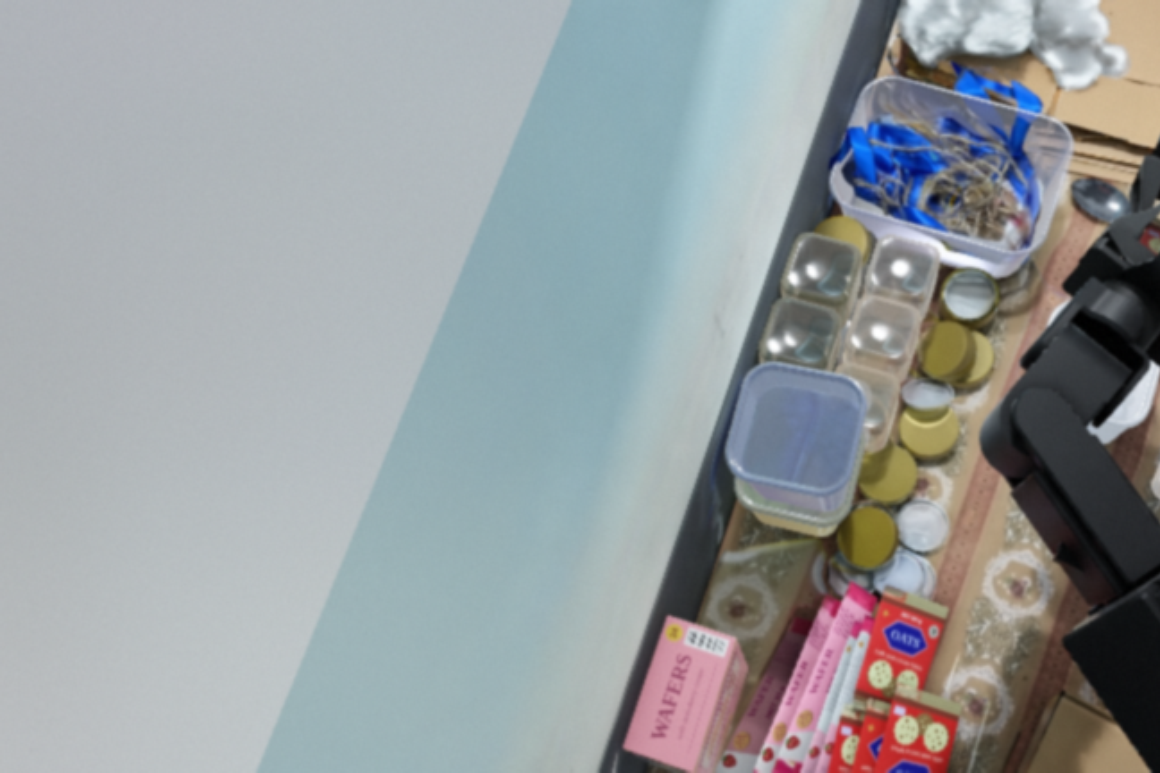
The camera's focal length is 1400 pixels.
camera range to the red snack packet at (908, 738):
1.23 meters
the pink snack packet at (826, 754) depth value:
1.22 meters
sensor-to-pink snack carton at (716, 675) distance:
1.11 meters
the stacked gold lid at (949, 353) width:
0.06 meters
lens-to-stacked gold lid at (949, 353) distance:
1.34 meters
